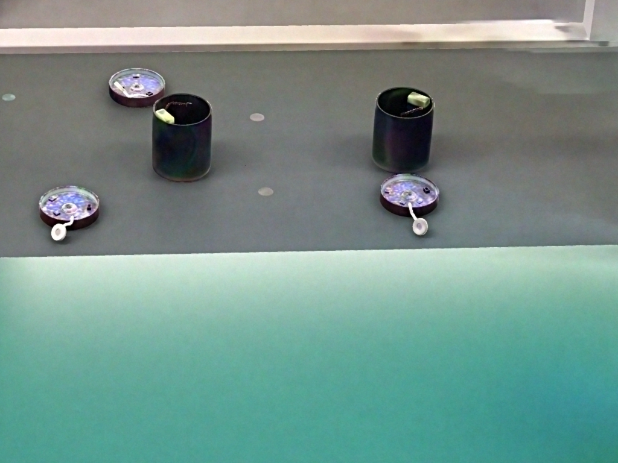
- If I'm looking through this camera, how far away is the black cylindrical container near 396,126 in feet? A rough figure will do. Use a full sentence.
- From the viewpoint of this photo, the black cylindrical container near 396,126 is 8 feet away.
- Which would the camera see as farther away: the surface at 578,330 or the surface at 284,55? Use a full sentence.
- Of the surface at 578,330 and the surface at 284,55, the one with the larger depth is the surface at 284,55.
- What depth does the camera see the surface at 136,5 at in feet? A rough figure will do. Use a full sentence.
- Looking through the camera, the surface at 136,5 is about 9 feet away.
